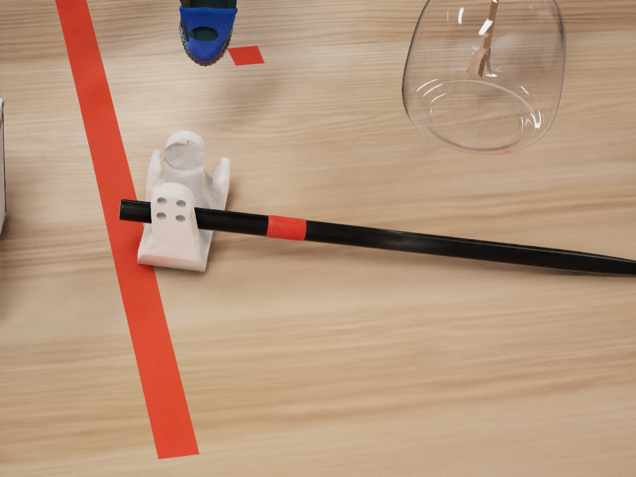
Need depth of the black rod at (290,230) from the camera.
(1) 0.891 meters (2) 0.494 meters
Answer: (1) 0.891 meters
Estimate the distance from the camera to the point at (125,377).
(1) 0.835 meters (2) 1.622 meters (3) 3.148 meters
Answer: (1) 0.835 meters
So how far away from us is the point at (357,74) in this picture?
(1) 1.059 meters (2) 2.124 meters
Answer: (1) 1.059 meters
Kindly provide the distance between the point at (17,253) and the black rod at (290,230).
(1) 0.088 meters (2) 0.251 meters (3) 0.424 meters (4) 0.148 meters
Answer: (4) 0.148 meters
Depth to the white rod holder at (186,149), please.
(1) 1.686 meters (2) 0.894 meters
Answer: (2) 0.894 meters
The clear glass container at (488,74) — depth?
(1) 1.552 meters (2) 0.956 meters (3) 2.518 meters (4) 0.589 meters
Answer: (2) 0.956 meters
